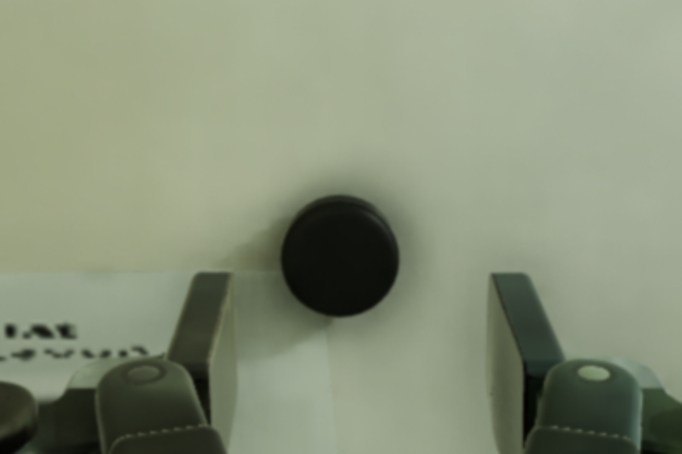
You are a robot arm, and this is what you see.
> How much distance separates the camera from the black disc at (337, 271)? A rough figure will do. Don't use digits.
Twenty centimetres.
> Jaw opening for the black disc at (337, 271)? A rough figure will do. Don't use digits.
Two centimetres.
